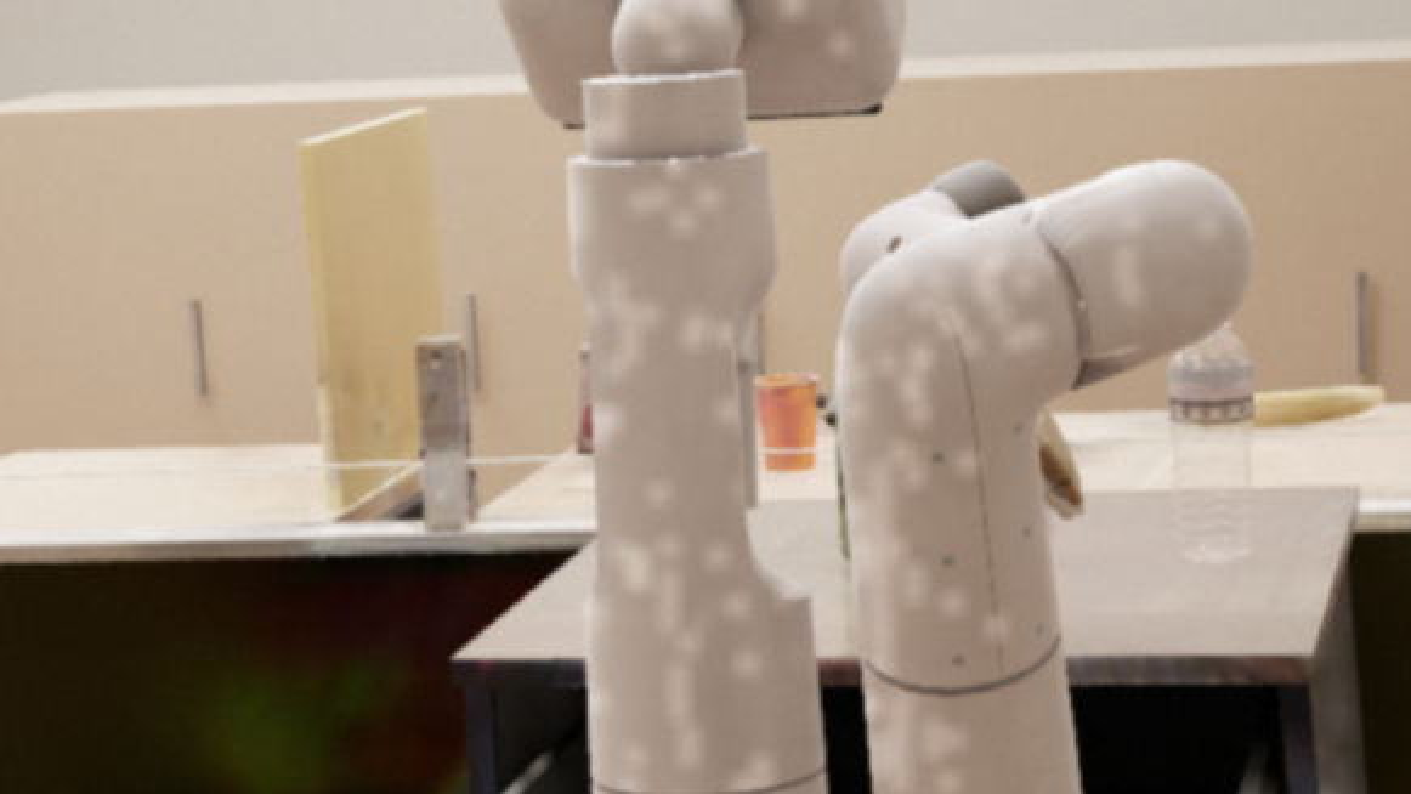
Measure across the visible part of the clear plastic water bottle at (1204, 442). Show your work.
True size ~ 5.6 cm
Opposite edges: (1173, 443), (1250, 442)
Size in the image = sqrt((1250 - 1173)**2 + (443 - 442)**2) = 77 px
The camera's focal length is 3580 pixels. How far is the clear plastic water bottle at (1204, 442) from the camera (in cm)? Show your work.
Distance from the camera = focal length * true size / size in the image = 3580 * 5.6 / 77 = 260.4 cm
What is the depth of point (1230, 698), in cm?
271.5
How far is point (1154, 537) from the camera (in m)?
2.764
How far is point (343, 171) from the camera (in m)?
3.528
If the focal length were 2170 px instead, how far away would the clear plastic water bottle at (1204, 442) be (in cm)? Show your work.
Distance from the camera = focal length * true size / size in the image = 2170 * 5.6 / 77 = 157.8 cm
